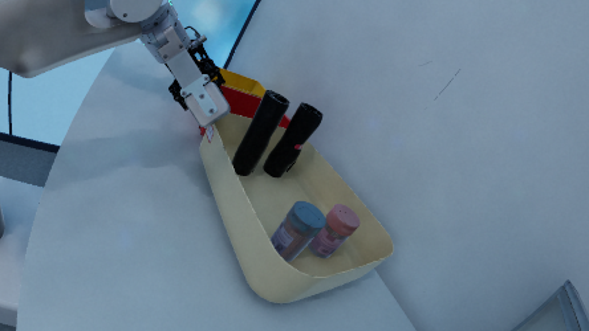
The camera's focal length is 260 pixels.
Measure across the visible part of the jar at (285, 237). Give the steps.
True size ≈ 4.6 cm
Endpoints: (276, 230), (302, 251)
Size in pixels = √((302 − 276)² + (251 − 230)²) = 33 px
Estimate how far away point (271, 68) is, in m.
0.884
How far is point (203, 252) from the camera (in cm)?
29.8
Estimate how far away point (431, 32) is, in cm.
40.5
